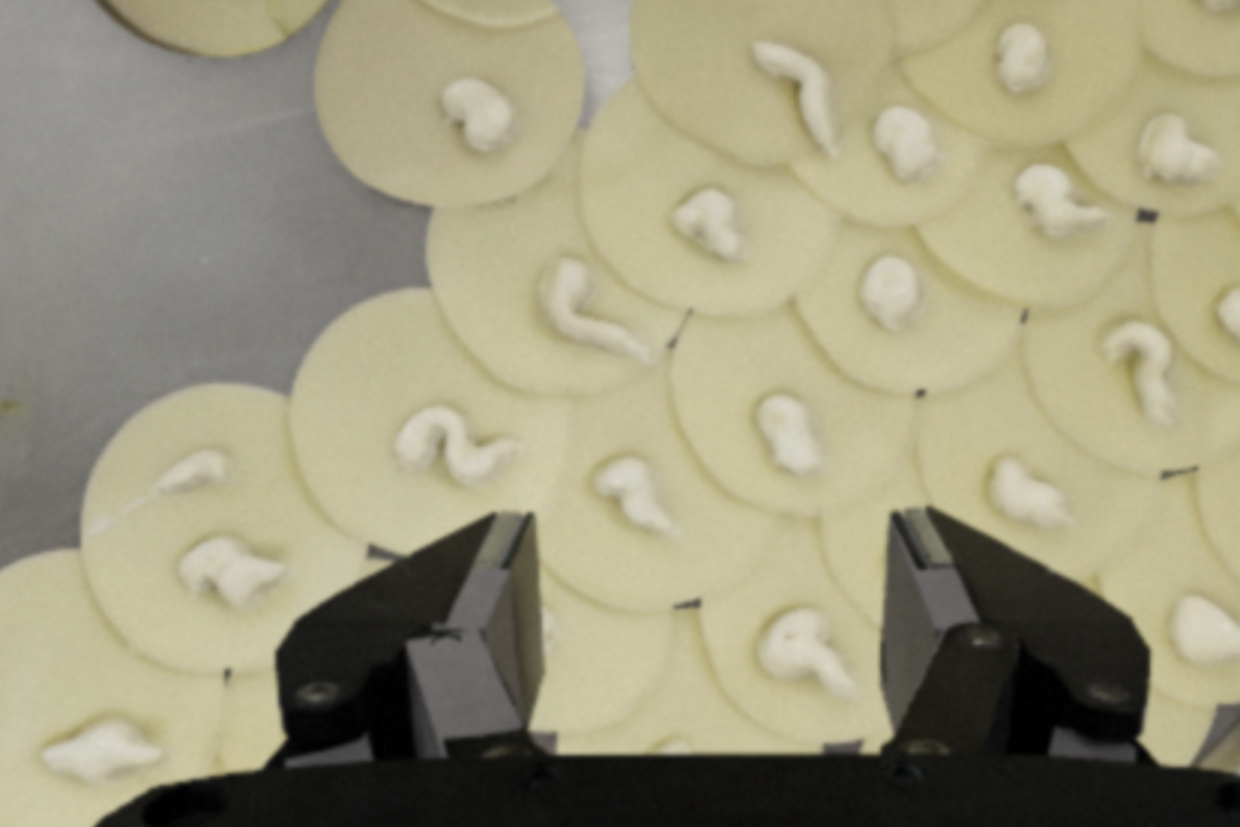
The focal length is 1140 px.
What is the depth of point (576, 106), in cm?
37.7
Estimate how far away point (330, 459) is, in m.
0.362
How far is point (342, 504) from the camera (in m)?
0.361
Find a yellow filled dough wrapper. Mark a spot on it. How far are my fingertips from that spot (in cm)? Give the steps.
Where the fingertips would meet: at (710, 593), depth ≈ 17.0 cm
Yellow filled dough wrapper: at (465, 43), depth ≈ 37.5 cm
Ahead = object depth - fingertip depth = 37.5 - 17.0 = 20.5 cm
Right of the fingertips ≈ -8.0 cm
Down from the fingertips ≈ -16.3 cm
Straight-line distance = √(ahead² + right² + down²) = √(20.5² + (-8.0)² + (-16.3)²) = 27.4 cm
